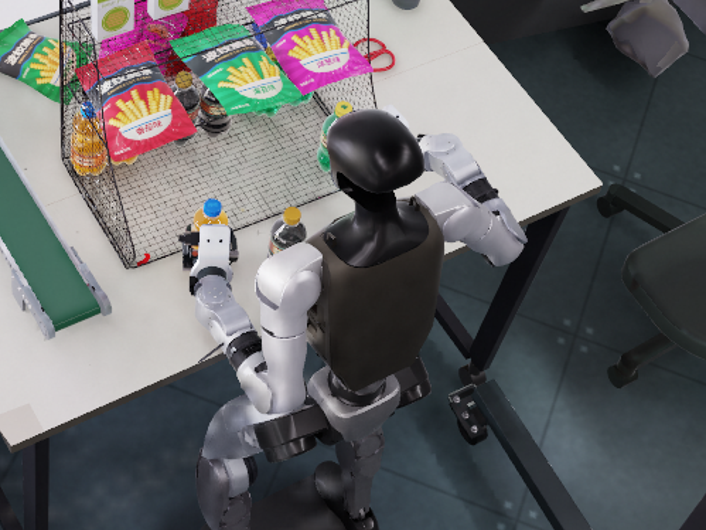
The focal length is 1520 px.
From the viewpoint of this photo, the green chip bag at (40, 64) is 2.75 meters away.
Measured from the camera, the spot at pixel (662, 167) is 3.91 meters away.
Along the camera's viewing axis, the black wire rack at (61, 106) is 2.56 meters out.
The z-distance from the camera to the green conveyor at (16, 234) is 2.48 meters.
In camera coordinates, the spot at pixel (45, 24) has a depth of 2.85 meters.
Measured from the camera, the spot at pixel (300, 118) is 2.81 meters away.
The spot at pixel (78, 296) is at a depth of 2.42 meters.
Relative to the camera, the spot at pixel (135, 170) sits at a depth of 2.68 meters.
